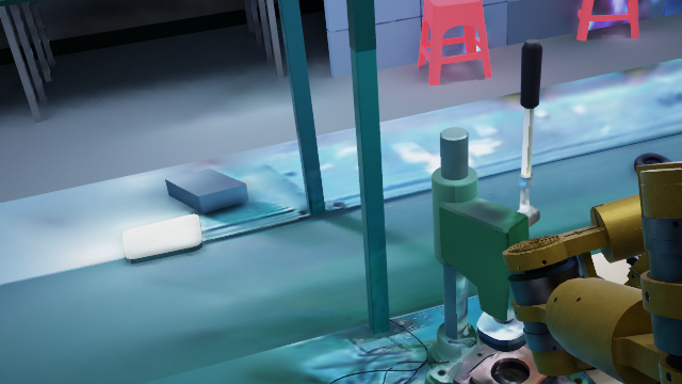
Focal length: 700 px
If you measured straight from the surface at (x=670, y=142) to the white slab located at (x=139, y=243) with a ruler, what would you get? Report lengths in feet. No need to be exact. Digits only. 4
Check which of the surface at (x=45, y=353) and the blue box located at (x=201, y=193) is farther from the camera. blue box located at (x=201, y=193)
what depth is the white slab located at (x=139, y=243) at
Report lengths in feet. No need to be exact. Digits only. 5
What's the range from the camera to the surface at (x=366, y=93)? Report lengths in feet. No need to be exact. Digits only. 3
